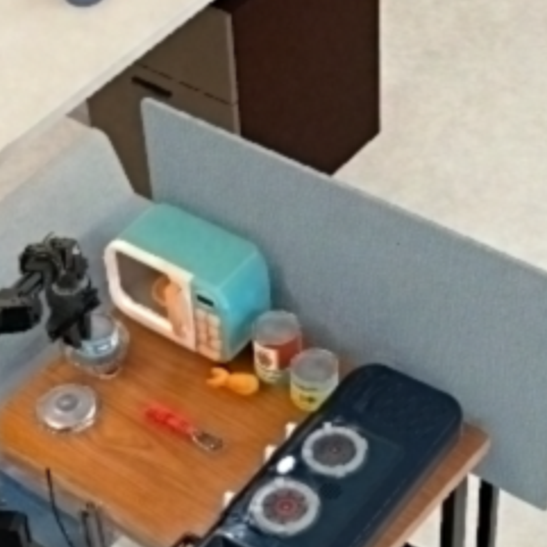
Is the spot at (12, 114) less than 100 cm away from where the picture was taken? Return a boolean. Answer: False
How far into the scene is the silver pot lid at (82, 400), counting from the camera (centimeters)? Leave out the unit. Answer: 239
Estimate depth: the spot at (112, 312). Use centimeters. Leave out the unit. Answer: 254
